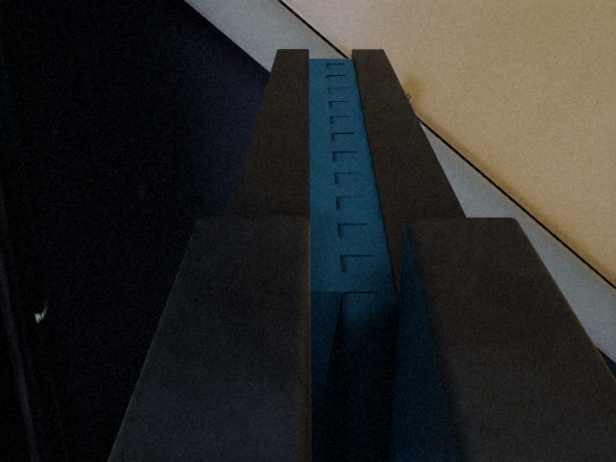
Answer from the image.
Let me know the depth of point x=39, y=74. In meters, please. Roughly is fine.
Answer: 0.28 meters
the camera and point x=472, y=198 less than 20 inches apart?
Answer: yep
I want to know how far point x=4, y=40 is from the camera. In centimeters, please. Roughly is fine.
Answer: 28 centimeters
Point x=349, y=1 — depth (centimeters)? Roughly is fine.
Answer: 25 centimeters
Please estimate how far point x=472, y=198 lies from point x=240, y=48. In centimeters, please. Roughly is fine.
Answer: 10 centimeters
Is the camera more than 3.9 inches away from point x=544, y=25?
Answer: yep
